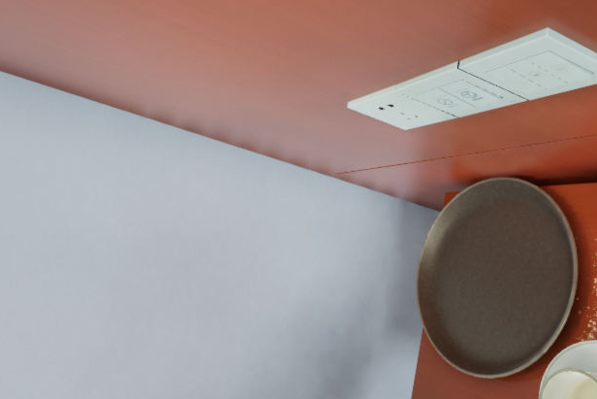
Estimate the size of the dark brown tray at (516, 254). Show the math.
Physical span ≈ 27.3 cm
Edge pixels: (496, 177), (496, 377)
Span in the image = 377 - 177 = 200 px
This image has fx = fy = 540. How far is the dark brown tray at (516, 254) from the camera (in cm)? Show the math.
Depth = focal length * physical span / span in the image = 540 * 27.3 / 200 = 73.7 cm
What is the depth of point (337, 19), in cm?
43.4
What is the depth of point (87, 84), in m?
0.788
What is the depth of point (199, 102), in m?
0.749
